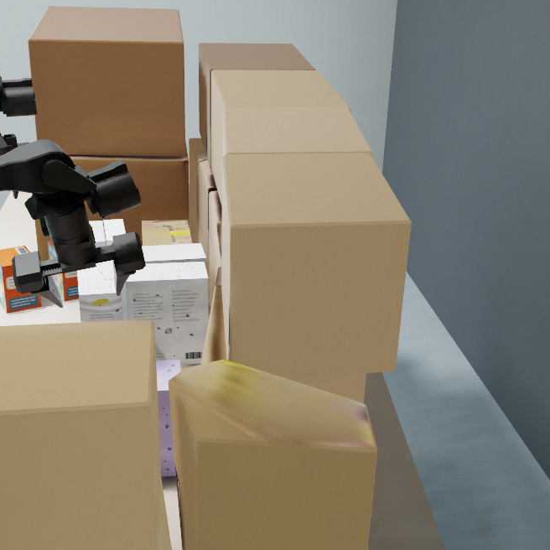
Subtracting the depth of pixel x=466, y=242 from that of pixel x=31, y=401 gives -2.26 metres.
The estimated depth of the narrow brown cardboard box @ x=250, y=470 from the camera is 0.93 metres.
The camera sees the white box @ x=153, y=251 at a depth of 1.60 metres.
